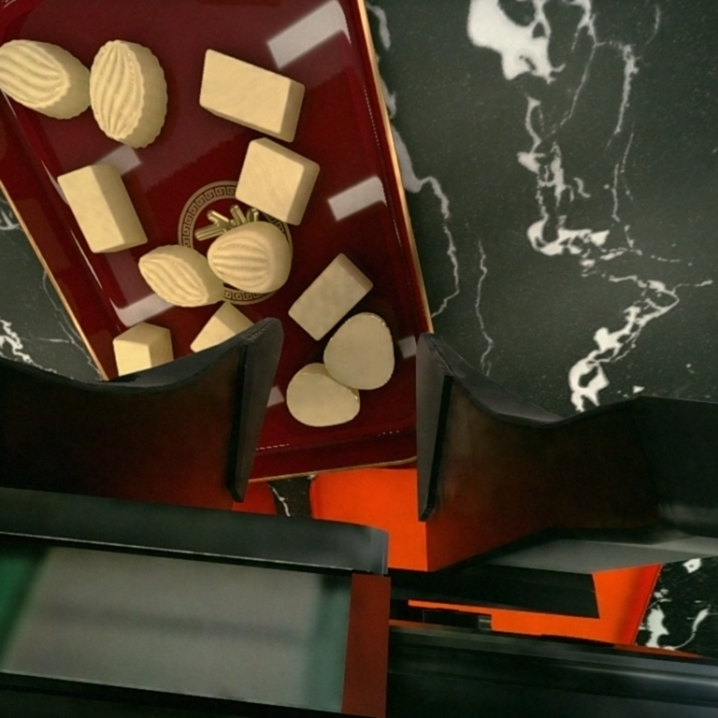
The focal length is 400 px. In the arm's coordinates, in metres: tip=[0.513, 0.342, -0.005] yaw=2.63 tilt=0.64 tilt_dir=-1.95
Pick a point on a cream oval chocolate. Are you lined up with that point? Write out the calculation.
Cream oval chocolate: pixel (122, 112)
Going straight down, the gripper lands at: (367, 292)
Gap right in the image ≈ -0.101 m
Gap up in the image ≈ 0.063 m
Image right, in the arm's axes = (cos(yaw), sin(yaw)) = (cos(2.63), sin(2.63)) = (-0.872, 0.490)
Image up, in the arm's axes = (-sin(yaw), cos(yaw)) = (-0.490, -0.872)
Move = gap right × image right + gap up × image up = -0.101 × (-0.872, 0.490) + 0.063 × (-0.490, -0.872) = (0.057, -0.104) m
Goal = tip + move = (0.513, 0.342) + (0.057, -0.104) = (0.570, 0.238) m
Distance to move = √(0.057² + (-0.104)²) = 0.119 m
Lined up (within 0.02 m)? 0.119 ≥ 0.02, so no
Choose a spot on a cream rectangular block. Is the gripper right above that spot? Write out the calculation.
Cream rectangular block: pixel (98, 205)
Going straight down, the gripper lands at: (367, 292)
Gap right in the image ≈ -0.119 m
Gap up in the image ≈ 0.027 m
Image right, in the arm's axes = (cos(yaw), sin(yaw)) = (cos(2.63), sin(2.63)) = (-0.872, 0.490)
Image up, in the arm's axes = (-sin(yaw), cos(yaw)) = (-0.490, -0.872)
Move = gap right × image right + gap up × image up = -0.119 × (-0.872, 0.490) + 0.027 × (-0.490, -0.872) = (0.091, -0.082) m
Goal = tip + move = (0.513, 0.342) + (0.091, -0.082) = (0.604, 0.260) m
Distance to move = √(0.091² + (-0.082)²) = 0.122 m
Lined up (within 0.02 m)? 0.122 ≥ 0.02, so no
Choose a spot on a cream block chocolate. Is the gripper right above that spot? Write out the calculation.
Cream block chocolate: pixel (251, 91)
Going straight down, the gripper lands at: (367, 292)
Gap right in the image ≈ -0.049 m
Gap up in the image ≈ 0.072 m
Image right, in the arm's axes = (cos(yaw), sin(yaw)) = (cos(2.63), sin(2.63)) = (-0.872, 0.490)
Image up, in the arm's axes = (-sin(yaw), cos(yaw)) = (-0.490, -0.872)
Move = gap right × image right + gap up × image up = -0.049 × (-0.872, 0.490) + 0.072 × (-0.490, -0.872) = (0.007, -0.087) m
Goal = tip + move = (0.513, 0.342) + (0.007, -0.087) = (0.520, 0.255) m
Distance to move = √(0.007² + (-0.087)²) = 0.087 m
Lined up (within 0.02 m)? 0.087 ≥ 0.02, so no
